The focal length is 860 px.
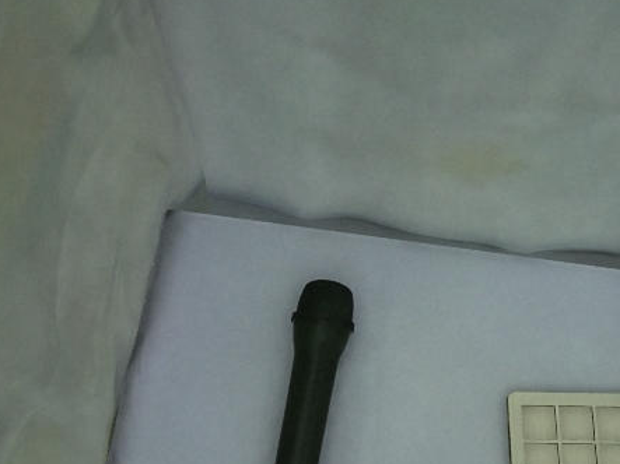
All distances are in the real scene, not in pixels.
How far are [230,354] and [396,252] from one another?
163mm

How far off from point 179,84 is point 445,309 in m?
0.280

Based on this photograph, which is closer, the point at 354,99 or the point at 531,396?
the point at 354,99

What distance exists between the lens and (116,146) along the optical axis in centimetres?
55.0

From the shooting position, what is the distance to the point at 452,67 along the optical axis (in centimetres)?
47.8

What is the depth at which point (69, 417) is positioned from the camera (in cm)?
56.0

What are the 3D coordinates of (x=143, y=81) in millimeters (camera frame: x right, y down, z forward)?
(-107, -97, 565)

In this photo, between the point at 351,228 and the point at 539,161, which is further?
the point at 351,228

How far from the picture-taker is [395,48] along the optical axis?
0.476 meters

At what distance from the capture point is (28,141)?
42.2 centimetres

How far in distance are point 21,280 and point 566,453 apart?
1.414ft

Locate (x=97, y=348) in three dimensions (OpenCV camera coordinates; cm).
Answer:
(-13.7, 7.5, 55.8)

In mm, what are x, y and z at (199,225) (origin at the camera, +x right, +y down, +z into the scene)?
(-94, -5, 735)

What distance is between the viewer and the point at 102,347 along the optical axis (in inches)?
22.50

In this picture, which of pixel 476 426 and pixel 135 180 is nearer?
pixel 135 180

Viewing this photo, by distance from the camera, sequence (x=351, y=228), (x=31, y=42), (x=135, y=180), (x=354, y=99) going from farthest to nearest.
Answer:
(x=351, y=228)
(x=135, y=180)
(x=354, y=99)
(x=31, y=42)

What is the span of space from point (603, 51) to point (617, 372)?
32.2 cm

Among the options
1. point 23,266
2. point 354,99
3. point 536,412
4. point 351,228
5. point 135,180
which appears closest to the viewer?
point 23,266

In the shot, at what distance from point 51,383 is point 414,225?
35.5cm

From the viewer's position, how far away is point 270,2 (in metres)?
0.493

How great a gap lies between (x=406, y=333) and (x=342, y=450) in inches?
4.27

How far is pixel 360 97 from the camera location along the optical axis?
538mm

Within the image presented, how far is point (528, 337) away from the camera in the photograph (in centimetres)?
69.2
